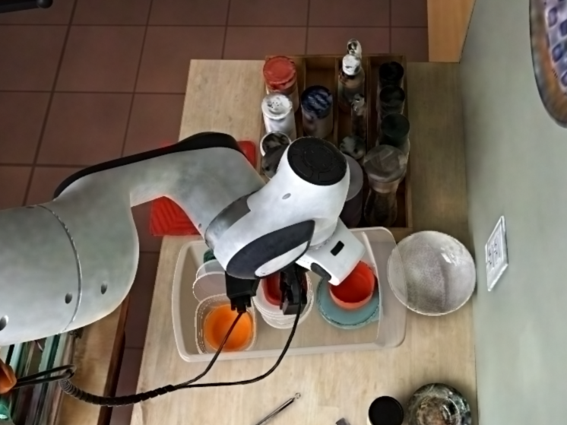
[INFO] the small round marbled dish at [432, 402] depth estimate (cm): 103.9
[INFO] pixel [106, 334] depth (cm): 118.3
[INFO] camera-to-pixel [49, 347] distance (cm): 113.4
[INFO] pixel [185, 228] vs pixel [147, 76] farther: pixel [147, 76]
